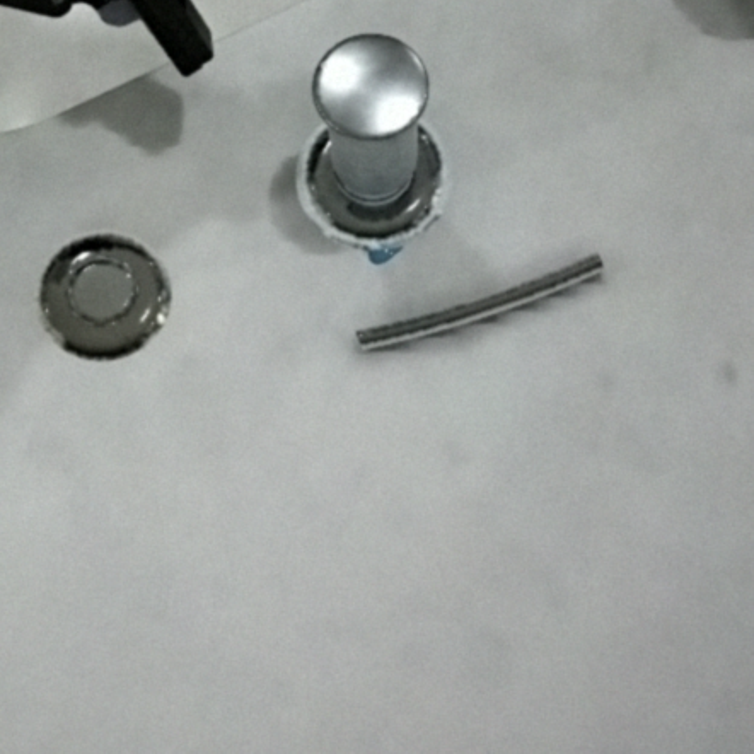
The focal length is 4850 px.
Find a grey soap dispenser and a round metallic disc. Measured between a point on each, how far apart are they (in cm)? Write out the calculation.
Grey soap dispenser: at (362, 99), depth ≈ 156.6 cm
Round metallic disc: at (96, 282), depth ≈ 163.3 cm
Gap across the image ≈ 10.4 cm
Depth gap = 163.3 - 156.6 = 6.7 cm
Total distance = sqrt(gap across the image^2 + depth gap^2) = sqrt(10.4^2 + 6.7^2) = 12.4 cm
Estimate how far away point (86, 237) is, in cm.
164.2
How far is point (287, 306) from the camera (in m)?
1.632
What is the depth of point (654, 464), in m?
1.602
